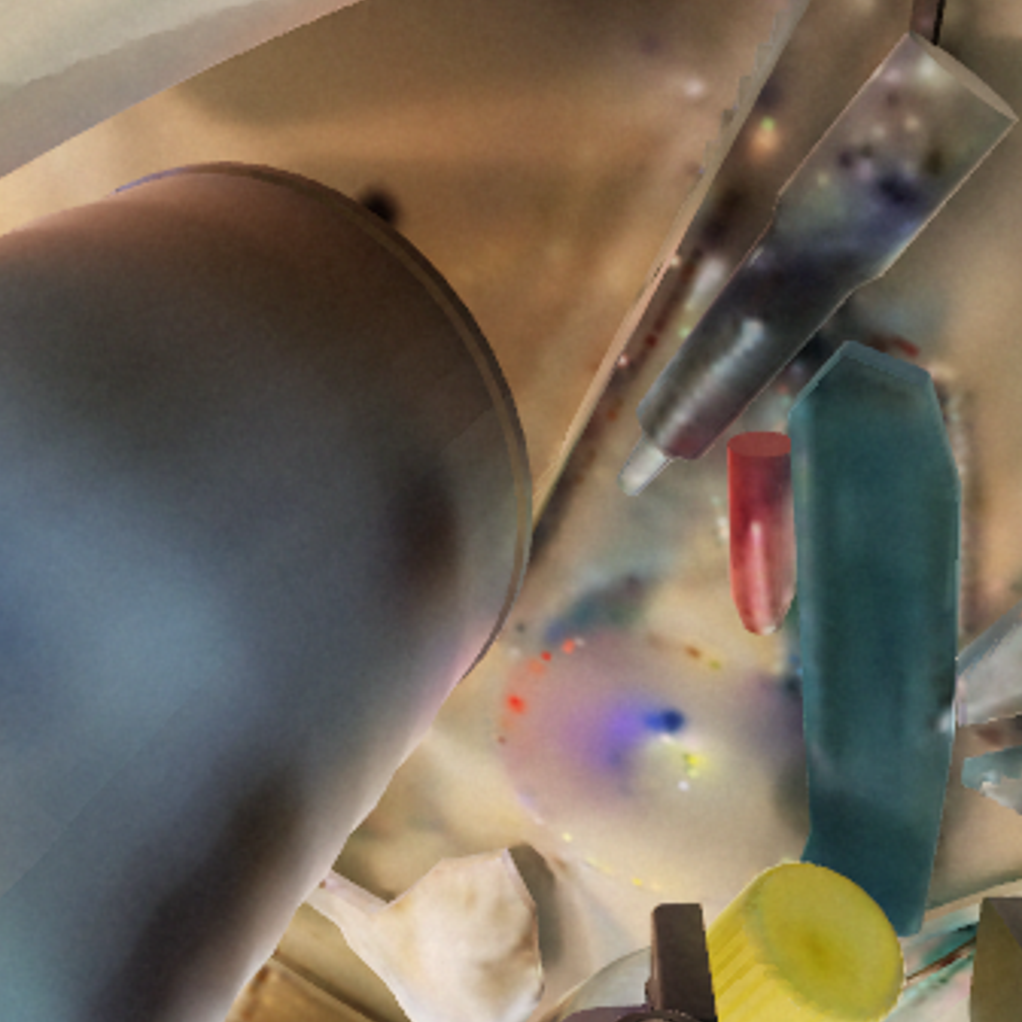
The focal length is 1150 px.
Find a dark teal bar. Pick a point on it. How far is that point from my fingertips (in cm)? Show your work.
Where the fingertips would meet: at (837, 955), depth ≈ 16.4 cm
Dark teal bar: at (901, 701), depth ≈ 17.0 cm
Forward = object depth - fingertip depth = 17.0 - 16.4 = 0.6 cm
Right of the fingertips ≈ 1.0 cm
Down from the fingertips ≈ -3.7 cm
Total distance = √(forward² + right² + down²) = √(0.6² + 1.0² + (-3.7)²) = 3.9 cm
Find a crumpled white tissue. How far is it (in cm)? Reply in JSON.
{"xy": [439, 932], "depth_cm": 22.4}
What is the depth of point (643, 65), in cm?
12.8
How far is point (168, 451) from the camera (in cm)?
10.2
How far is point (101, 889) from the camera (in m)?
0.08
